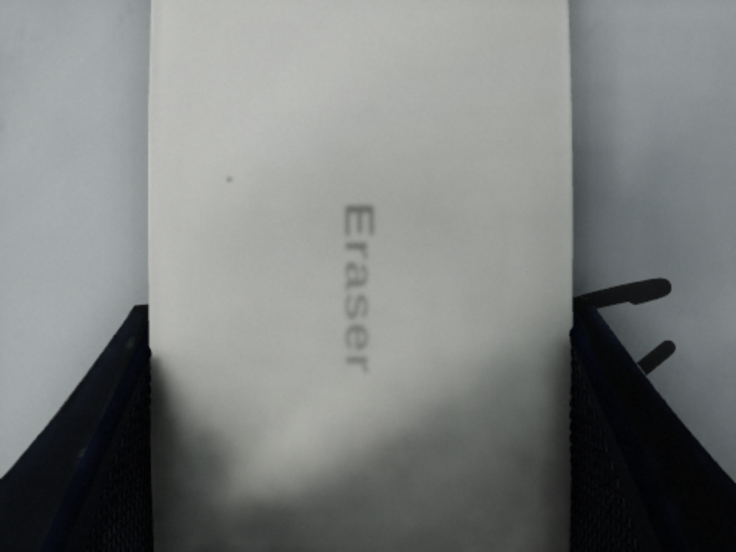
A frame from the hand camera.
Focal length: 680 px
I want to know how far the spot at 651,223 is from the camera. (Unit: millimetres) 124mm
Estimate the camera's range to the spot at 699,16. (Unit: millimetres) 124mm
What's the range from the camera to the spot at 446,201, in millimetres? 93mm
